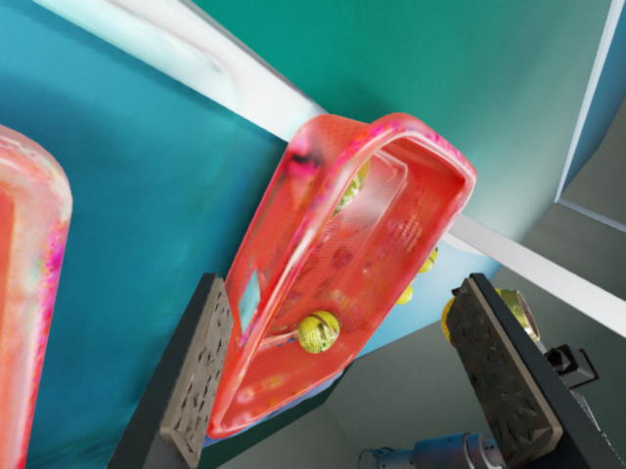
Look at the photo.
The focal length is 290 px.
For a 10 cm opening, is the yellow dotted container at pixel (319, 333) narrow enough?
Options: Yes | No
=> Yes
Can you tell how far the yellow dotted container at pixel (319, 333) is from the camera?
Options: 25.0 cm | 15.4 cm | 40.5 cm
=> 40.5 cm
